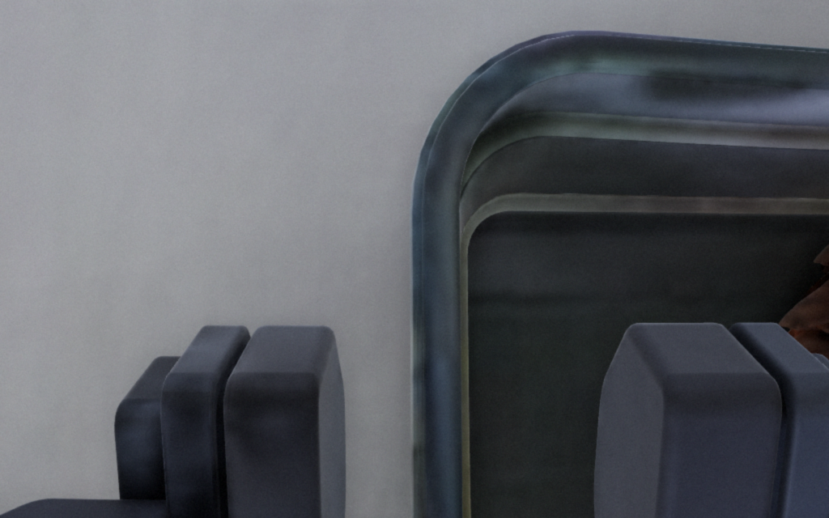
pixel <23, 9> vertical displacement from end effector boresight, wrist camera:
up by 52mm
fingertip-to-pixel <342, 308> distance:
63mm
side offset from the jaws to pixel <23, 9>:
left by 77mm
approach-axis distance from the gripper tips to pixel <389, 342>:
58mm
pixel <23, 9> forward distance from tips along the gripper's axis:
69mm
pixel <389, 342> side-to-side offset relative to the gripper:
left by 11mm
